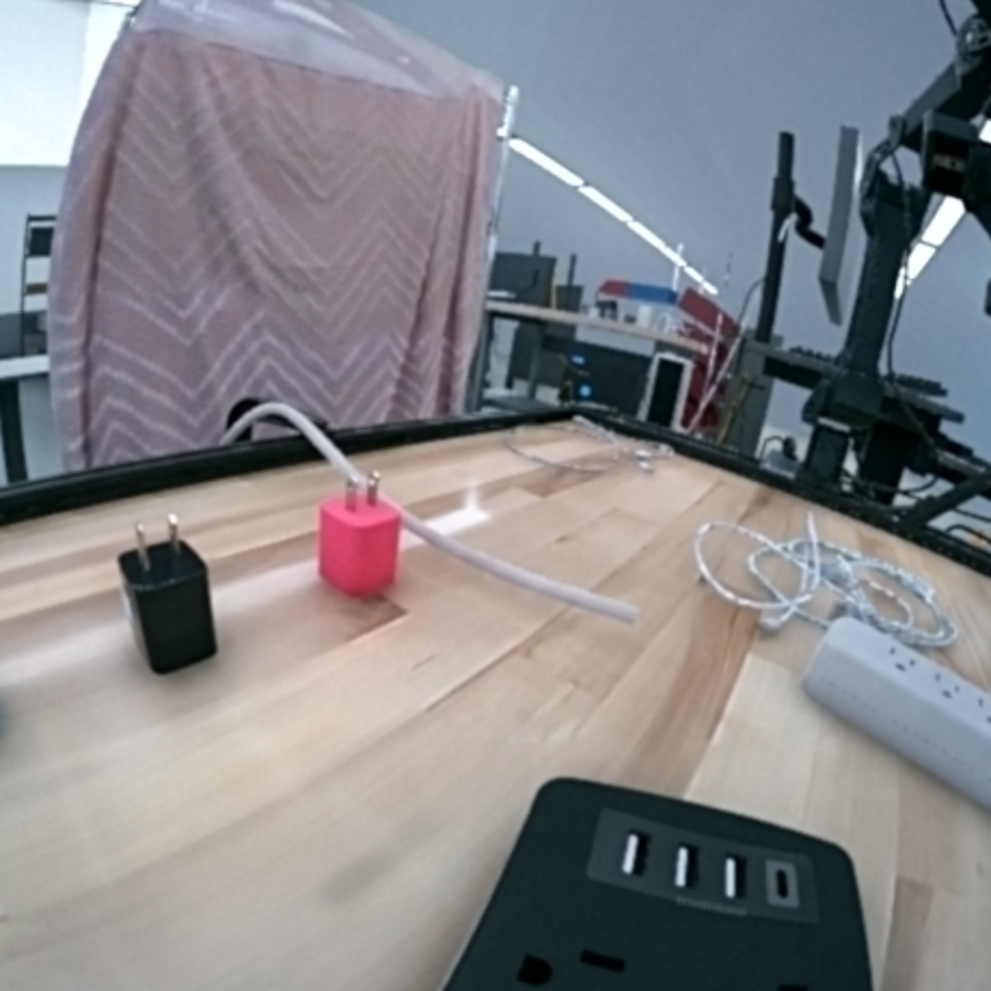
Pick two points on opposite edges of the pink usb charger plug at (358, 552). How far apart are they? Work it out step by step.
Actual size: about 5.1 cm
Endpoints: (356, 597), (361, 492)
Size in pixels = sqrt((361 - 356)^2 + (597 - 492)^2) = 105 px
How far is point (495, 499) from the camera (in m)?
0.37
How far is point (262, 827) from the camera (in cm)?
11.0
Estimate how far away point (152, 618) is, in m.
0.14
